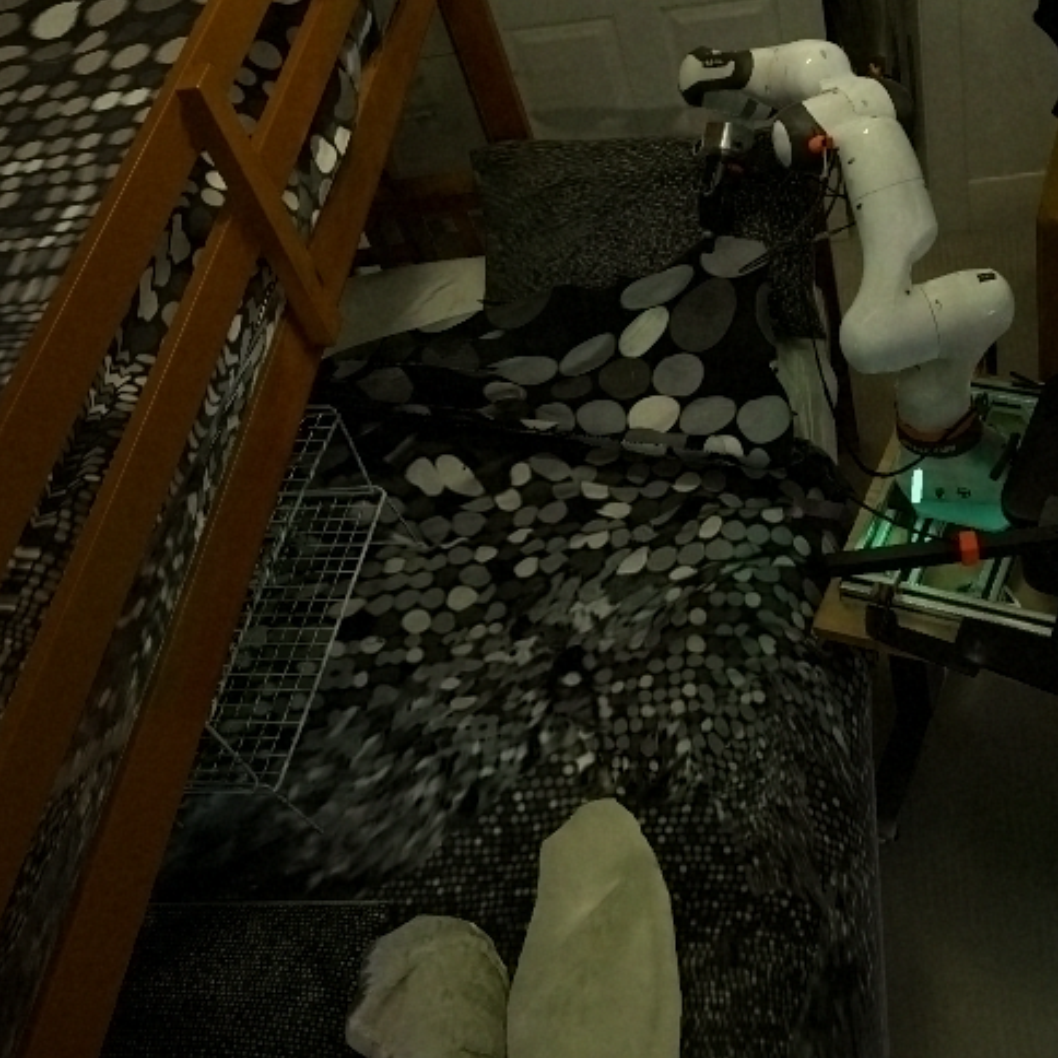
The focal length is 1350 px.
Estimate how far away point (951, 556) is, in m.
1.60
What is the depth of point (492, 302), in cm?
255.7
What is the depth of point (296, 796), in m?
2.07
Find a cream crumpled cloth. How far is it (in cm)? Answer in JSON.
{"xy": [571, 1004], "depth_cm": 173.3}
